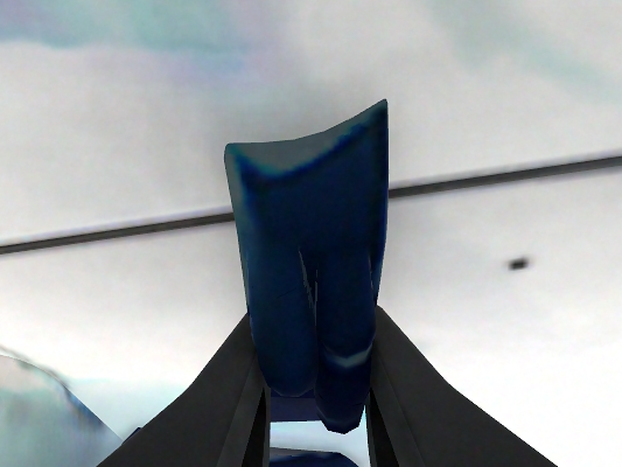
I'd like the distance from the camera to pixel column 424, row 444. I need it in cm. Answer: I'd estimate 6.5 cm.
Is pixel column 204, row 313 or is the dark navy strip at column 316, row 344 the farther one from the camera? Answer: Farther: pixel column 204, row 313
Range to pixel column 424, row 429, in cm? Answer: Close to 6.8 cm.
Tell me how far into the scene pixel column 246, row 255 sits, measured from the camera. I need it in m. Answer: Pixel column 246, row 255 sits about 0.091 m away.
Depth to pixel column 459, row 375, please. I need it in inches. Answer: Approximately 6.7 in.
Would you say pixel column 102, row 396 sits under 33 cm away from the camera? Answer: Yes
